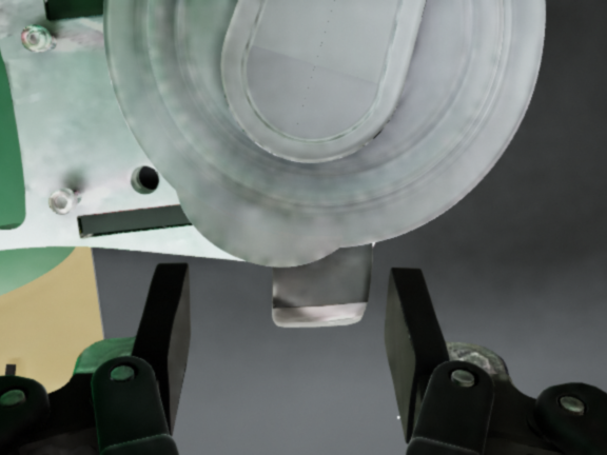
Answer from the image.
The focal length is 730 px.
1. How far into the scene is the bolt @ [39, 42], counting from the camera (millimeters)?
345
2. How far off is pixel [446, 178] from whoever took this picture (millimeters)?
149
3. Tell me how far into the scene pixel [355, 15] sits, measured from the camera. [millimeters]
139
4. Of the two, pixel [204, 309] and pixel [122, 50], which one is farther back?
pixel [204, 309]
